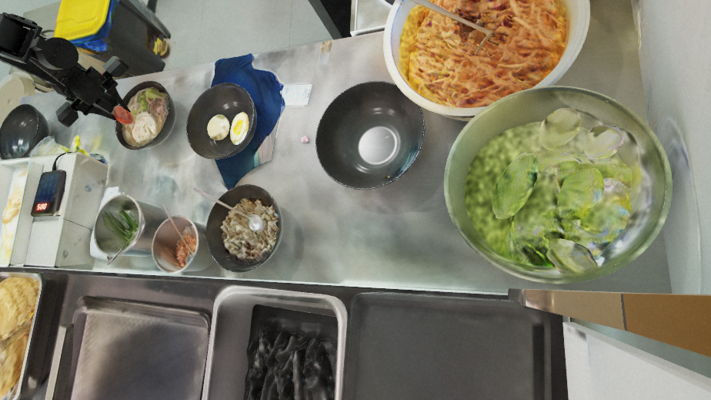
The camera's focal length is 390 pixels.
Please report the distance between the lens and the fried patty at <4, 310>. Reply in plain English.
The depth is 36.3in.
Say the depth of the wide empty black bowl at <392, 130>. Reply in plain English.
Approximately 33.9in.
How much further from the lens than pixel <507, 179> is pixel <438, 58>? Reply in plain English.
It's 4.9in deeper.
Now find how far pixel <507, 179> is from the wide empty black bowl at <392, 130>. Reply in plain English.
Roughly 11.4in.
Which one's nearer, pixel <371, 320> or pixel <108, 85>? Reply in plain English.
The closer one is pixel <371, 320>.
